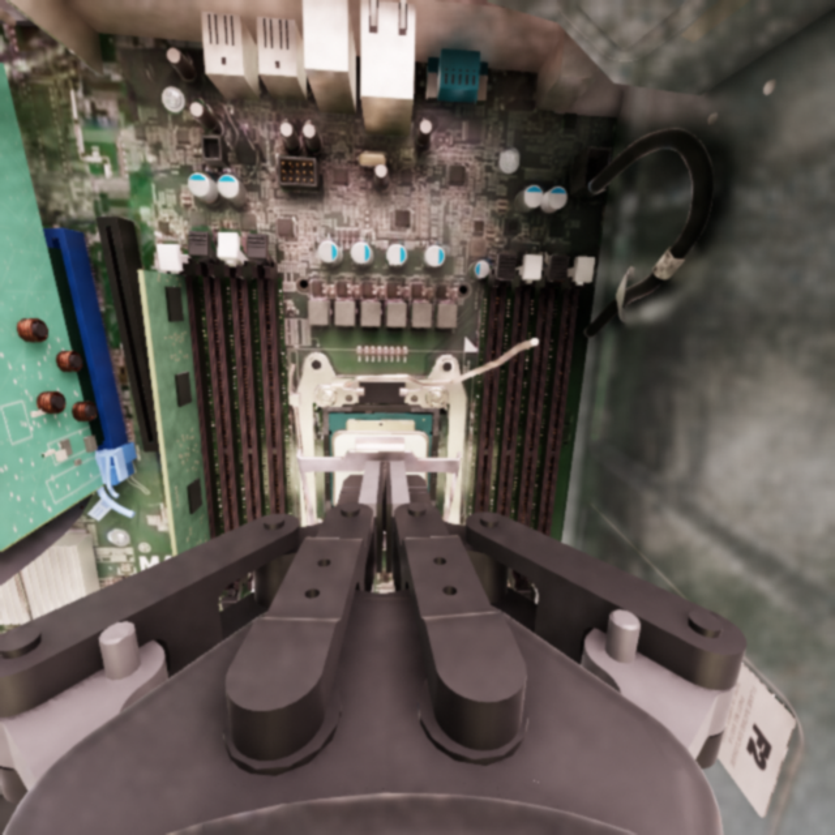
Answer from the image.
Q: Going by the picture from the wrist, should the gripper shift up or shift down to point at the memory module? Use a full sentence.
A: In the gripper's camera frame, the direction toward the memory module is up.
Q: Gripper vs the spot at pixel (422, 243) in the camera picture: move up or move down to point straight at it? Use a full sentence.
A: To line up on the spot at pixel (422, 243), the camera view shows the gripper should go up.
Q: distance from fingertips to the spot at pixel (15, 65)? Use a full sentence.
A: Measured from the fingertips, the spot at pixel (15, 65) is 200 mm away.
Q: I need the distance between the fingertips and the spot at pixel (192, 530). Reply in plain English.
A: Distance from the fingertips to the spot at pixel (192, 530): 89 mm.
